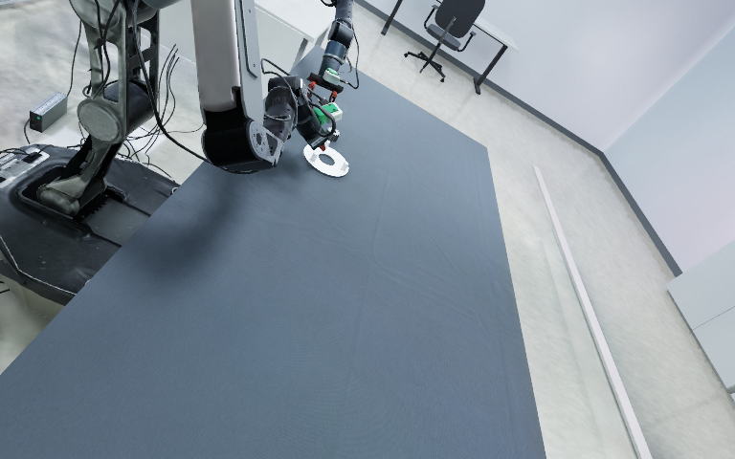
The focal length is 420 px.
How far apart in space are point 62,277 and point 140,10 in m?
0.789

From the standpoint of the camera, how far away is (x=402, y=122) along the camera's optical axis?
5.357 ft

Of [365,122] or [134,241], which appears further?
[365,122]

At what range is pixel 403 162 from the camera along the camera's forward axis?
1407 millimetres

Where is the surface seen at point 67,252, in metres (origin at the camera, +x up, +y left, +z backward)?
(-0.072, 0.921, -1.275)

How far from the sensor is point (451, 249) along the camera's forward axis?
3.882ft

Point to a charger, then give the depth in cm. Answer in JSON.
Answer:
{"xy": [47, 106], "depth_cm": 188.3}

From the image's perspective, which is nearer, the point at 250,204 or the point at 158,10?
the point at 250,204

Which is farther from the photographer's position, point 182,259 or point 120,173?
point 120,173

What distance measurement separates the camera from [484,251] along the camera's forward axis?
126.3 centimetres

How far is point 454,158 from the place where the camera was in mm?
1642

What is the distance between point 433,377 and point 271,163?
0.518 m

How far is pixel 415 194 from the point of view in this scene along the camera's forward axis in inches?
51.09

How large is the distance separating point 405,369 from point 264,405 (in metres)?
0.291

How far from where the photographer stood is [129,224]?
1448mm

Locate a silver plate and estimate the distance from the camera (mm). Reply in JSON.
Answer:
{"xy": [319, 165], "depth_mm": 1131}

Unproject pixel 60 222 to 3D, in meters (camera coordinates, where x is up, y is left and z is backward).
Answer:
(0.023, 0.964, -1.305)

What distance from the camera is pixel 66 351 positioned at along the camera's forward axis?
1.820 feet

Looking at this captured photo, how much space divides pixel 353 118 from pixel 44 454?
1.215 m
